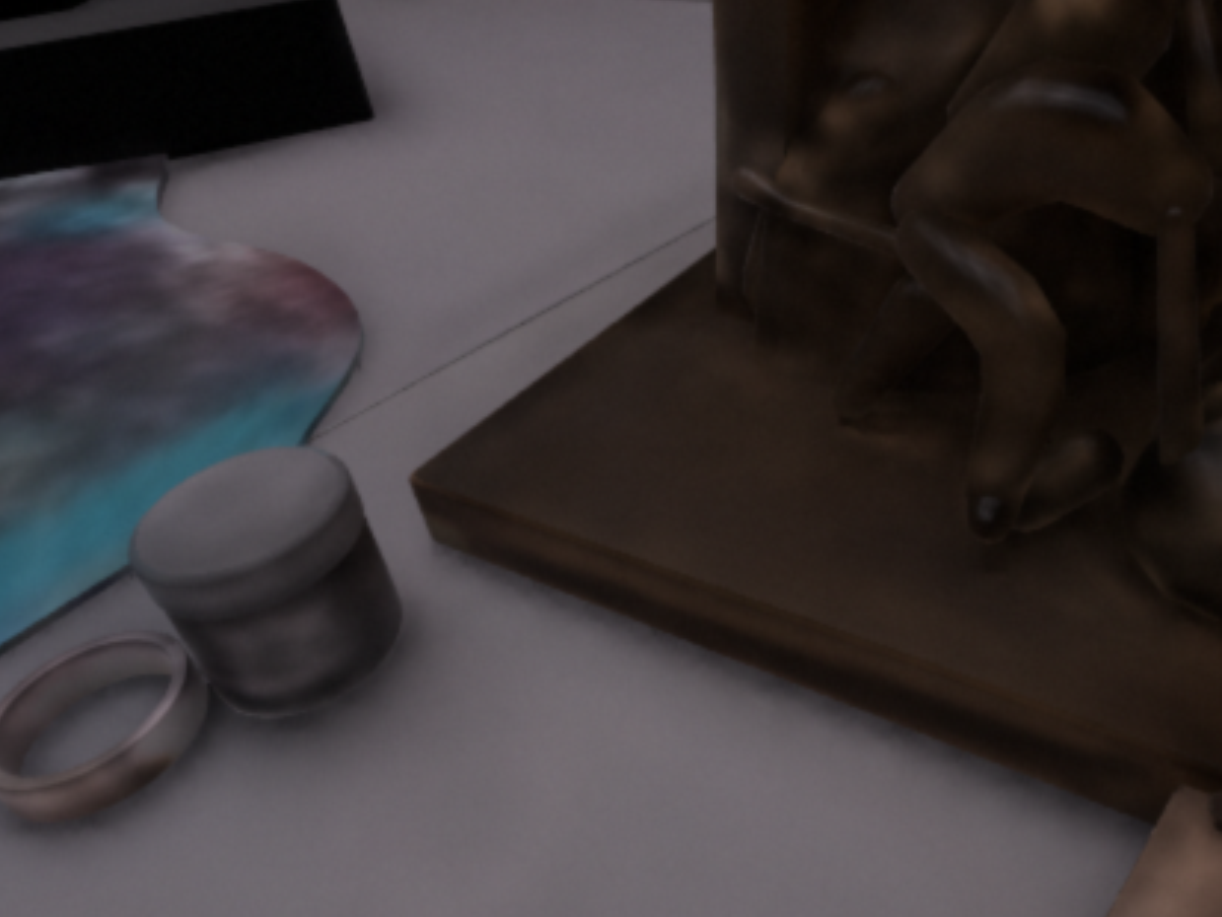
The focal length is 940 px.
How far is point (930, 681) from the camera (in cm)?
23.0
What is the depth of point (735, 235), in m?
0.357
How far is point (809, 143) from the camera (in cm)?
32.2
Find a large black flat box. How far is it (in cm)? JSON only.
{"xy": [241, 10], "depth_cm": 68.8}
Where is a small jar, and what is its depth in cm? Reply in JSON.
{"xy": [267, 601], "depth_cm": 24.5}
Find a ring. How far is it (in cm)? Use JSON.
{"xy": [113, 767], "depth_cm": 24.6}
